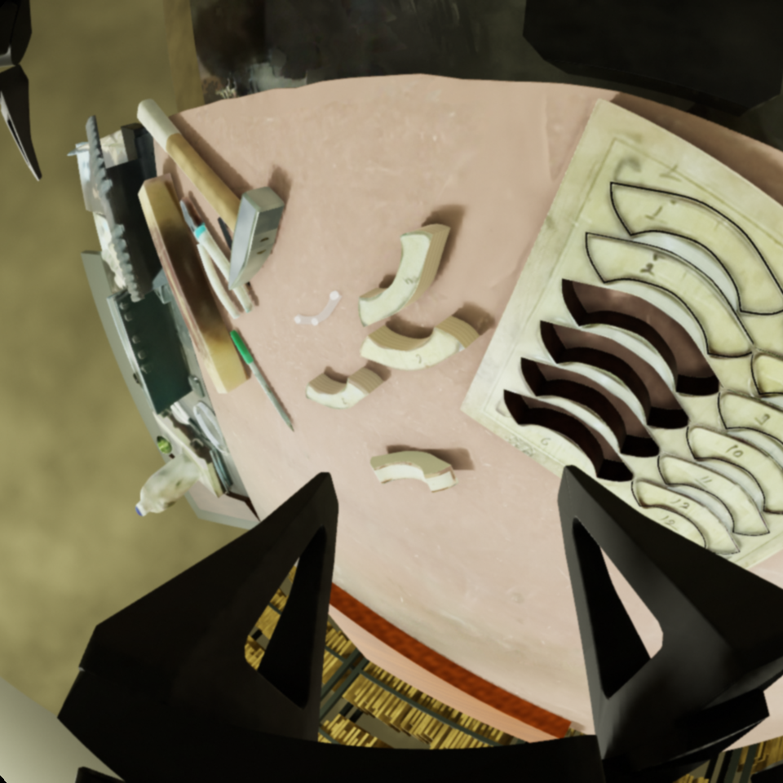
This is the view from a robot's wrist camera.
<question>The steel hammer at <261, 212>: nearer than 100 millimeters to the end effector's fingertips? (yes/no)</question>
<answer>no</answer>
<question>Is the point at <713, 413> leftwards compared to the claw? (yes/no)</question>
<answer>no</answer>
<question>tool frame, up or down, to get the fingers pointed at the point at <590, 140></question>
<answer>up</answer>
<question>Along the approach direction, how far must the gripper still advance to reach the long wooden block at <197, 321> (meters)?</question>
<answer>0.330 meters</answer>
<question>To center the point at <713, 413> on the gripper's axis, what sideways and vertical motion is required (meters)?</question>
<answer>0.140 meters to the right and 0.024 meters down</answer>
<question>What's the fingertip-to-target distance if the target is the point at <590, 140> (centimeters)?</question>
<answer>15.6 centimeters</answer>
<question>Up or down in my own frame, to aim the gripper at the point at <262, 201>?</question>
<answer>up</answer>
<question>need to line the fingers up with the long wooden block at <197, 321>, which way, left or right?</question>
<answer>left</answer>
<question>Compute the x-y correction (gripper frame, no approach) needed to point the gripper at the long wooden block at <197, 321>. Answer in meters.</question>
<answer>0.293 meters to the left and 0.068 meters down</answer>
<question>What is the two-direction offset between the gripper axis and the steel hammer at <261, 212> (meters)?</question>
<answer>0.141 meters to the left and 0.057 meters up</answer>
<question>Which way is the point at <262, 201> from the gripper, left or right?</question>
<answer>left</answer>
